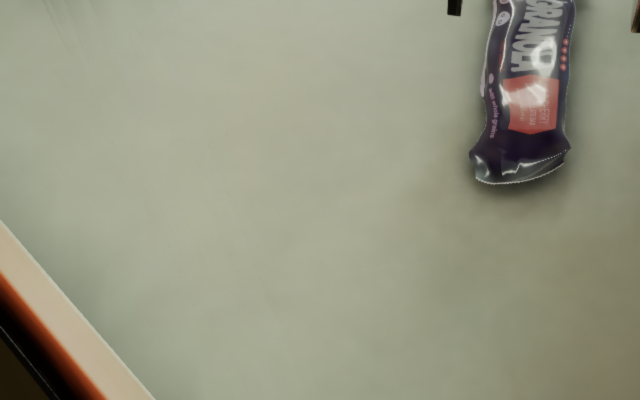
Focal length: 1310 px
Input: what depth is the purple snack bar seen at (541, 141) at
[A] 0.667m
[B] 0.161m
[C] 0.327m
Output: A
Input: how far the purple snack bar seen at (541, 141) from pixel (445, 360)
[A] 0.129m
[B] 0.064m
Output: A
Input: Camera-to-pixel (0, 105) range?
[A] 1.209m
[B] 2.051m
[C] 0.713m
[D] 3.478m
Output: C
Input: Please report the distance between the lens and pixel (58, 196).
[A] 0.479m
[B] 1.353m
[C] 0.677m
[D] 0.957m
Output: C
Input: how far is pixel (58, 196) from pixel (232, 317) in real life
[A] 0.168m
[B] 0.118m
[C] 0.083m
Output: B
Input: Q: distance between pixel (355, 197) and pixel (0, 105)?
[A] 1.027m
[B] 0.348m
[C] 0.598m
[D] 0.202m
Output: D
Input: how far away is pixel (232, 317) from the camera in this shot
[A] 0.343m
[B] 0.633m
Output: B
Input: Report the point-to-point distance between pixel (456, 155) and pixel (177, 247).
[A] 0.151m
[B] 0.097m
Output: A
